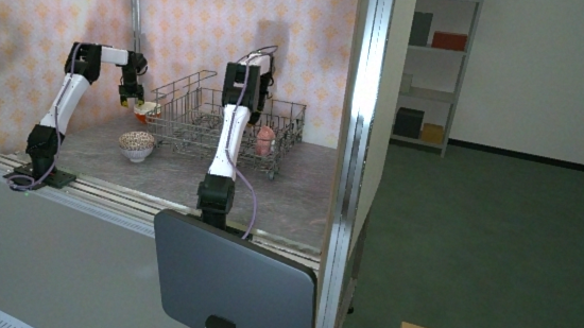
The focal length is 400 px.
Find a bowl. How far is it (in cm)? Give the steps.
Pixel: (130, 137)
Opposite edges: (118, 141), (153, 141)
Size in the image = 153 - 118 = 35 px
Real size ~ 11.6 cm
Distance from the camera = focal length * real size / size in the image = 400 * 11.6 / 35 = 132.6 cm
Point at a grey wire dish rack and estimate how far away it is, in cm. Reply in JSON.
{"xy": [220, 121], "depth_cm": 172.6}
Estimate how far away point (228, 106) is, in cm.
105.3
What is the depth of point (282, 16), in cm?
160.1
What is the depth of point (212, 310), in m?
0.390
